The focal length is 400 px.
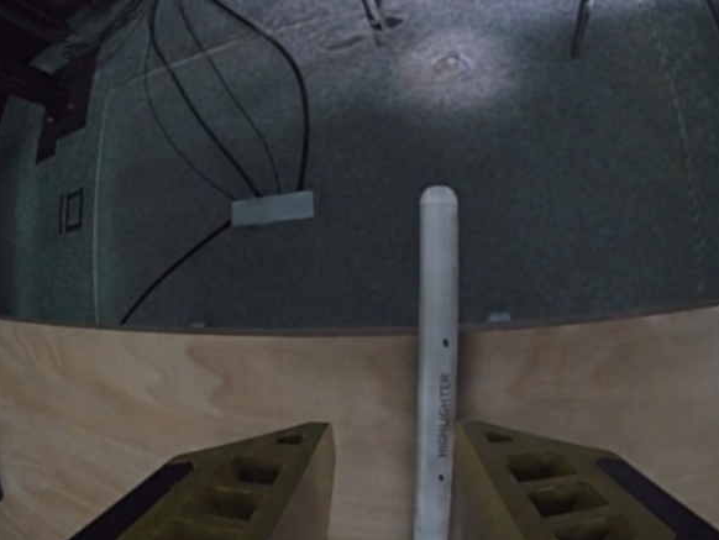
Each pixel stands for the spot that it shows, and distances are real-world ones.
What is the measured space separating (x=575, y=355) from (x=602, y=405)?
2.2 centimetres

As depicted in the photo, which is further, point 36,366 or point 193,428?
point 36,366

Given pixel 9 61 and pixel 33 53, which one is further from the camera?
pixel 33 53

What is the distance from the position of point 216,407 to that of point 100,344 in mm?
80

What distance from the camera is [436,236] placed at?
12.2 cm

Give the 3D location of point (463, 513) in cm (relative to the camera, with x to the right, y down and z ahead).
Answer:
(2.2, 5.4, 7.7)

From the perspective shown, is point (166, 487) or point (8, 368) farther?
point (8, 368)

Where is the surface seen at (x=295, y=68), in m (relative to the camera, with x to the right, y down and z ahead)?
(-0.145, -0.436, 0.800)

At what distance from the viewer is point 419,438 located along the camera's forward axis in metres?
0.12

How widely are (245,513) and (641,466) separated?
13.8 cm

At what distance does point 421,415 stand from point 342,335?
4.1cm

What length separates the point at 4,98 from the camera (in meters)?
0.89

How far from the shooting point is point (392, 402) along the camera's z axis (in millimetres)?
138

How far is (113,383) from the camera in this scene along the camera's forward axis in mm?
178

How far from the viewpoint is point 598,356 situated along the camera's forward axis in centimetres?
11.9

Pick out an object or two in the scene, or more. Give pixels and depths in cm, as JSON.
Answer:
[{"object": "white marker", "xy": [433, 323], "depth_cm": 12.3}]

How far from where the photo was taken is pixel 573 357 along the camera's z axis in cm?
12.1

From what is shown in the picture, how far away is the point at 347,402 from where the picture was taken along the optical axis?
143 mm
